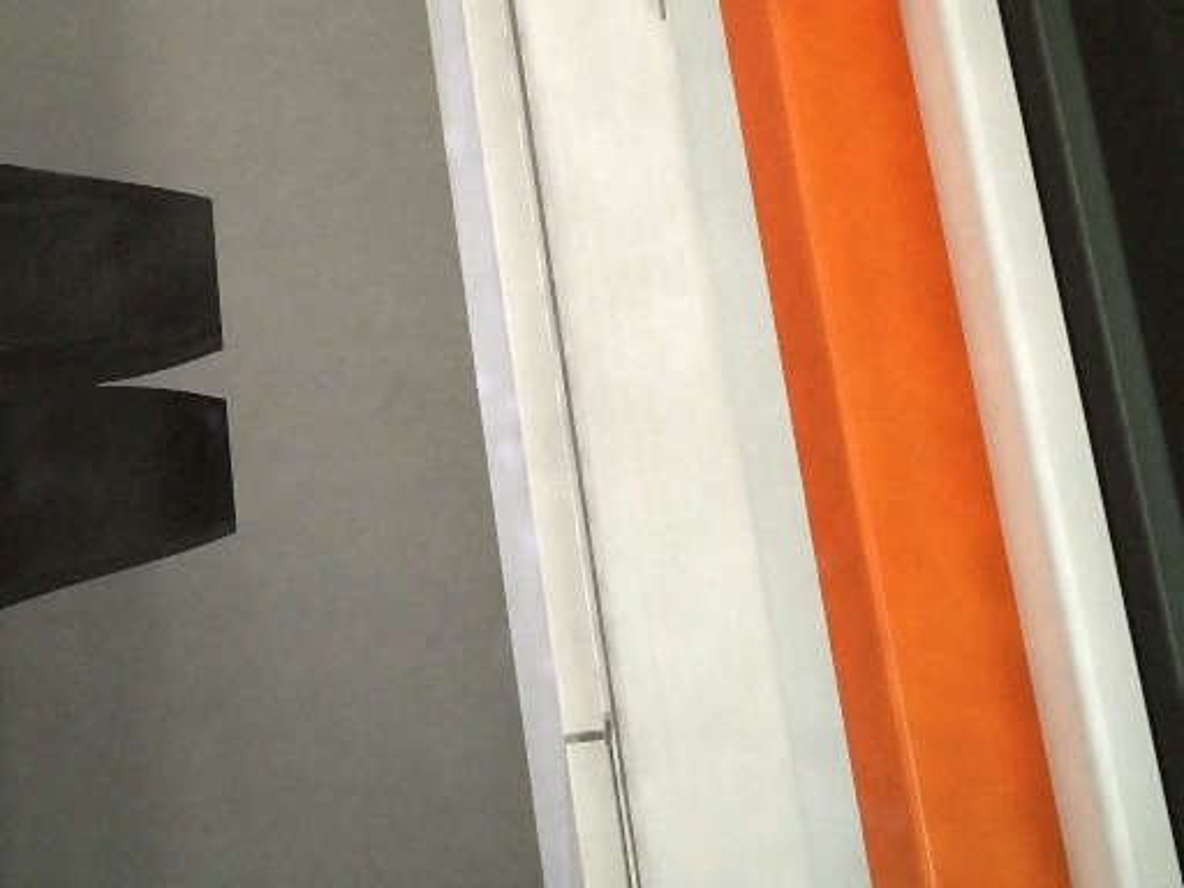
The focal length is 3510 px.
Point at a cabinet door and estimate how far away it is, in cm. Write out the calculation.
Location: (595, 778)
Edge pixels: (569, 816), (619, 813)
Span in pixels = √((619 - 569)² + (816 - 813)²) = 50 px
Real span ≈ 1.3 cm
Distance from the camera = focal length · real span / span in pixels = 3510 · 1.3 / 50 = 91.3 cm
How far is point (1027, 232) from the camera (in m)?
0.52
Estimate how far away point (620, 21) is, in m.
0.67
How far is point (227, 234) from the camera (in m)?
1.62
